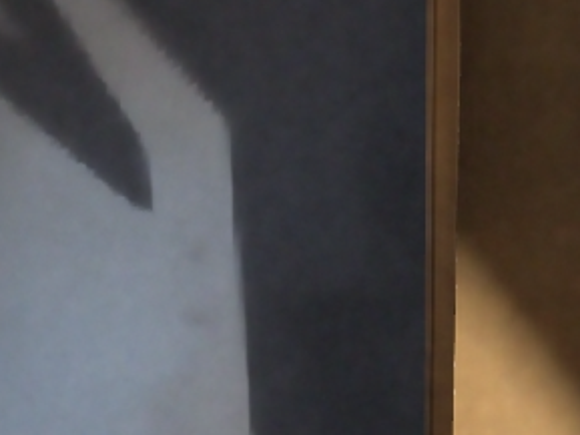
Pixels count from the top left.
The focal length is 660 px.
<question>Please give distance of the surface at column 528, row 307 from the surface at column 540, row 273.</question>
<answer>8 mm</answer>
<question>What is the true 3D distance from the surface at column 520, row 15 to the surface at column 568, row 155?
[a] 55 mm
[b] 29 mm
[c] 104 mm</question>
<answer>b</answer>
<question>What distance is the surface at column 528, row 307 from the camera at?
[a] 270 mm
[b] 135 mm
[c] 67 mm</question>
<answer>b</answer>
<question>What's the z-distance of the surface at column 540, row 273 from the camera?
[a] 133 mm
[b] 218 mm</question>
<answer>a</answer>
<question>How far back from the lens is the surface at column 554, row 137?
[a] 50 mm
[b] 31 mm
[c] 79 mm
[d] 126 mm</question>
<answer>d</answer>
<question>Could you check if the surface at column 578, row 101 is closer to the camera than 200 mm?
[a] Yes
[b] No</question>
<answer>a</answer>
